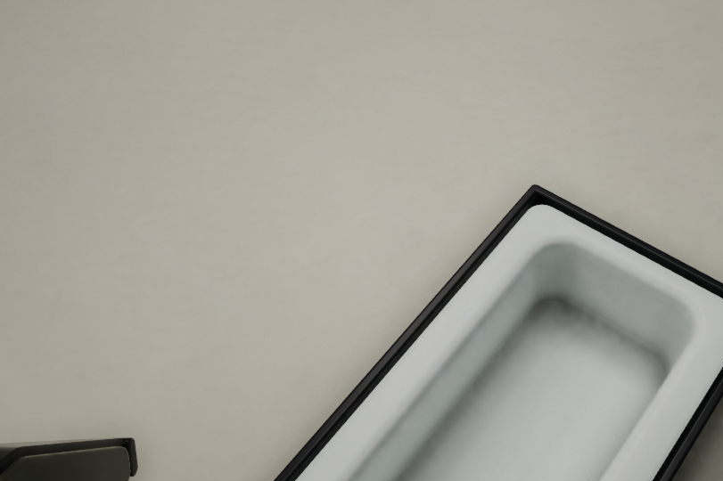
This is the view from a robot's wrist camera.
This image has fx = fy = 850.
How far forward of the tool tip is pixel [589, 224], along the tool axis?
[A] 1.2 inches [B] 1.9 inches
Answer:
A
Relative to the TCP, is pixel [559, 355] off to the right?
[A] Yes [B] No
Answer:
A
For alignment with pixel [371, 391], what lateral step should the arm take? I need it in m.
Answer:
left by 0.011 metres
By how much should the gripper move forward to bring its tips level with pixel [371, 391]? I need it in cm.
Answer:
0.7 centimetres
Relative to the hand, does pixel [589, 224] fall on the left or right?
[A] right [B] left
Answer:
A
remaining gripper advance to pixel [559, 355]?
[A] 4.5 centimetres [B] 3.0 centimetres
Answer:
B
